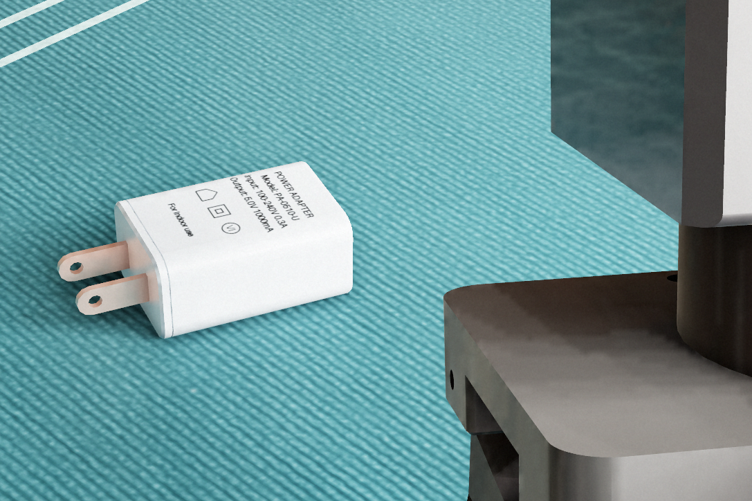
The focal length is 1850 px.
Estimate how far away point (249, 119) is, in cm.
44.9
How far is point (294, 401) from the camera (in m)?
0.367
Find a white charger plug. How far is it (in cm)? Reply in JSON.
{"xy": [308, 239], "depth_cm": 38.1}
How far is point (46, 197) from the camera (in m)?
0.419
